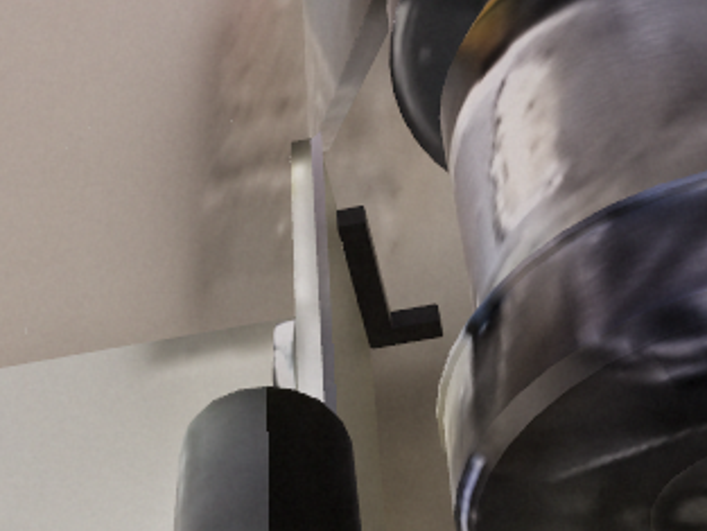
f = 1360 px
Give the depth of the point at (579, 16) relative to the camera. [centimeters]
47cm

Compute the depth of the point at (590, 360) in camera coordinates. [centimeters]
36cm

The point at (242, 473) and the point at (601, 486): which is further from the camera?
The point at (601, 486)

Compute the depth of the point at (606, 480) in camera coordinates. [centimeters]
39cm

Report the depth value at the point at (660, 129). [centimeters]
42cm

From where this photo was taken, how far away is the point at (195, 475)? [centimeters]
14cm

